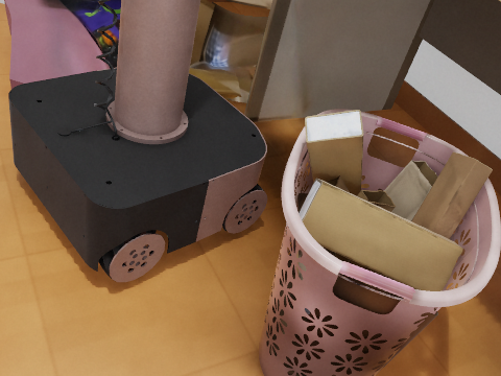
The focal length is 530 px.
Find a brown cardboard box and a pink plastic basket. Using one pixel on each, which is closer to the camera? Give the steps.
Brown cardboard box: pixel (445, 209), depth ≈ 97.3 cm
Pink plastic basket: pixel (317, 265), depth ≈ 81.0 cm
Comparison: 81.0 < 97.3
Closer to the camera: pink plastic basket
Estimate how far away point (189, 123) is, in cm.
128.8
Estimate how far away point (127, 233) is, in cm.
107.0
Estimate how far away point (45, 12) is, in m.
1.72
